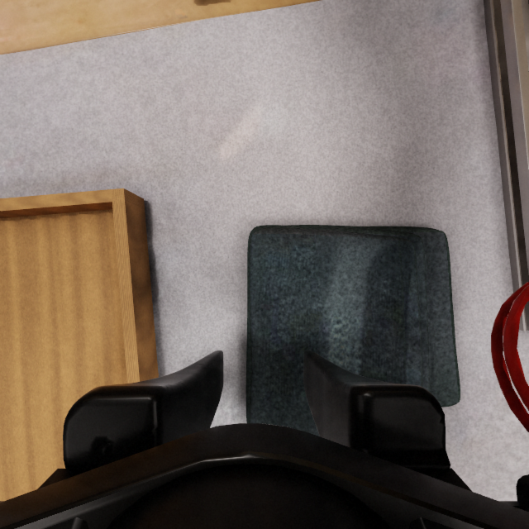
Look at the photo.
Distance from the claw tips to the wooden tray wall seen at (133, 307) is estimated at 8.9 centimetres.
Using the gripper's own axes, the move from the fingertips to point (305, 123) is 3.3 centimetres right, 16.1 centimetres up and 5.2 centimetres forward.
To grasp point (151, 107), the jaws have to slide left.
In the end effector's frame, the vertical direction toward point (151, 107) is up.
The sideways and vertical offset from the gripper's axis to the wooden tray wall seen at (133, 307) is 8.1 centimetres left and 2.9 centimetres up.
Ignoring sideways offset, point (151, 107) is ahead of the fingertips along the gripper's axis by 5.4 centimetres.
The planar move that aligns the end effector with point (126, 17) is 10.4 centimetres left and 24.6 centimetres up.
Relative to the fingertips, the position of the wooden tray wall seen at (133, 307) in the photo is higher.
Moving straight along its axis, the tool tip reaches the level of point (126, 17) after 6.1 centimetres.
